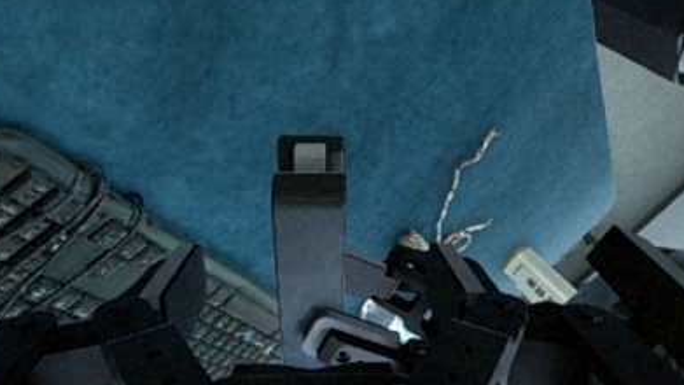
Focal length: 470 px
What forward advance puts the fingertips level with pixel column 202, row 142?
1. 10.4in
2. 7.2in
2
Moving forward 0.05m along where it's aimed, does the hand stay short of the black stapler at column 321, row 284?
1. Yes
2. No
2
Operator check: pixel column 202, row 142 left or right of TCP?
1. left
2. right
1
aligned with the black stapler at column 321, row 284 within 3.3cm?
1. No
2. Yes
2
